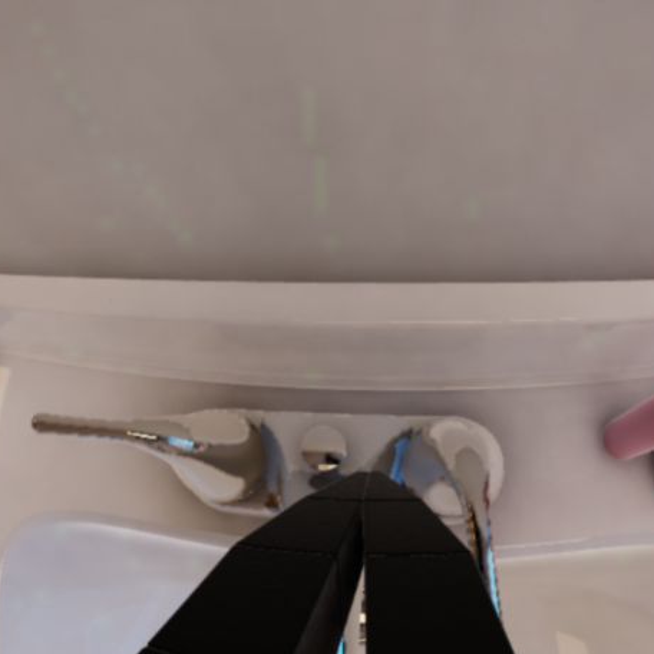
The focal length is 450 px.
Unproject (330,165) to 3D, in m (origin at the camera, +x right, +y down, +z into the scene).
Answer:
(0.000, -0.049, 0.131)

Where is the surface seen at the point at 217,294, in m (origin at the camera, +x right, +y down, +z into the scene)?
(-0.045, -0.012, 0.182)

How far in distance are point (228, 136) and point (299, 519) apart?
0.341 ft

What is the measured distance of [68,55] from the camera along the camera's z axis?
0.317ft

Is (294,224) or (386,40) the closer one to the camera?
(386,40)

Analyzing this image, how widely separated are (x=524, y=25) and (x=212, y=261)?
15.2 cm

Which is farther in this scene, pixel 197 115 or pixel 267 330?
pixel 267 330

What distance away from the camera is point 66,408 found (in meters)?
0.238

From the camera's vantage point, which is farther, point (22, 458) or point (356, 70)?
point (22, 458)

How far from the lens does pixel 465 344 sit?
17.5cm

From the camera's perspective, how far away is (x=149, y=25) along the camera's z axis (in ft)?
0.292

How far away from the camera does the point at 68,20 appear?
0.086 m

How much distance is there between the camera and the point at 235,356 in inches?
8.13

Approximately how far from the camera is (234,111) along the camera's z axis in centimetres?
11.4

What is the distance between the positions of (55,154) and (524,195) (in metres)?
0.165

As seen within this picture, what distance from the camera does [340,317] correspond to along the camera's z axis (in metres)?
0.170

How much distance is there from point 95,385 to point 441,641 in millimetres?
248
